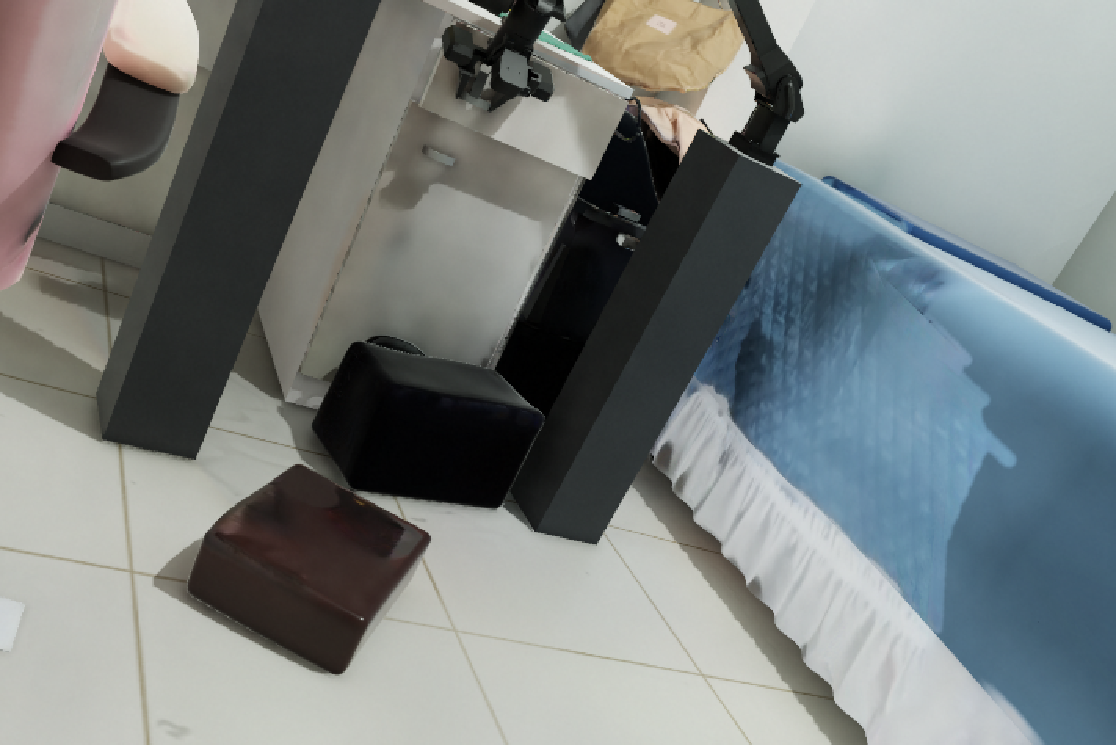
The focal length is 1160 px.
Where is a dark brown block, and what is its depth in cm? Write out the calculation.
Location: (315, 592)
Edges: (221, 517), (389, 608)
Apparent size = √((389 - 221)² + (608 - 517)²) = 191 px
Physical size ≈ 24.6 cm
Depth = focal length · physical size / apparent size = 1160 · 24.6 / 191 = 149.4 cm
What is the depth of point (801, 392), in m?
2.171
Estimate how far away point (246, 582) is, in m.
1.438
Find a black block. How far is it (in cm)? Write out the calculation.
Location: (472, 425)
Edges: (324, 396), (523, 463)
Apparent size = √((523 - 324)² + (463 - 396)²) = 210 px
Physical size ≈ 36.8 cm
Depth = focal length · physical size / apparent size = 1160 · 36.8 / 210 = 203.3 cm
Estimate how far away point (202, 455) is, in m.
1.814
